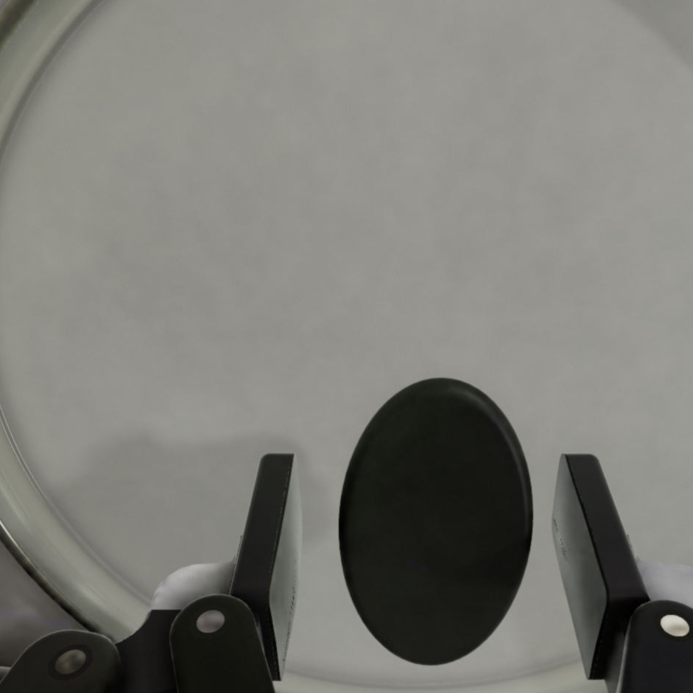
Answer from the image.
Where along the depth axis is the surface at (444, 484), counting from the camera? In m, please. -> 0.126m
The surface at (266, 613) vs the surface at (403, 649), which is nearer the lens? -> The surface at (266, 613)
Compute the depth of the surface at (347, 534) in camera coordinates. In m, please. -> 0.131m
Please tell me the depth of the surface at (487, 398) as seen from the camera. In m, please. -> 0.120m
